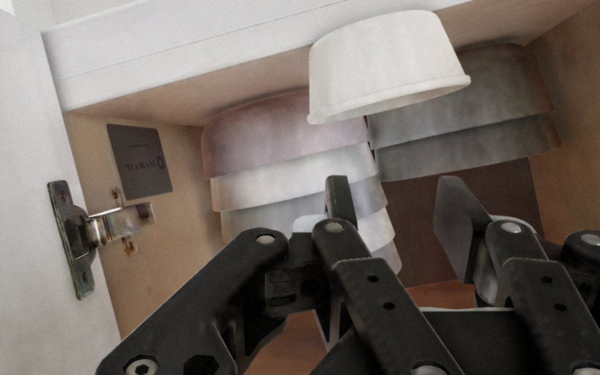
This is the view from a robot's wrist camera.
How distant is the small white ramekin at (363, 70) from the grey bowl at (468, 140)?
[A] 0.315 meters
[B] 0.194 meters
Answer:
[B] 0.194 meters
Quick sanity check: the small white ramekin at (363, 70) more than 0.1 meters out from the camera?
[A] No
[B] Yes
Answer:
[B] Yes
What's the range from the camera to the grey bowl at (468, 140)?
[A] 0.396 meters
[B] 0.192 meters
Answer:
[A] 0.396 meters
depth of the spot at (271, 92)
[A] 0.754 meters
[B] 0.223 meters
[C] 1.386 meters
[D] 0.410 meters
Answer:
[D] 0.410 meters
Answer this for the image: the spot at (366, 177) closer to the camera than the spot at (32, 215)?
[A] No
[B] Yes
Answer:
[A] No
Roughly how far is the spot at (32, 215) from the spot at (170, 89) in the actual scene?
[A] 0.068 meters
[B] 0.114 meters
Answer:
[B] 0.114 meters
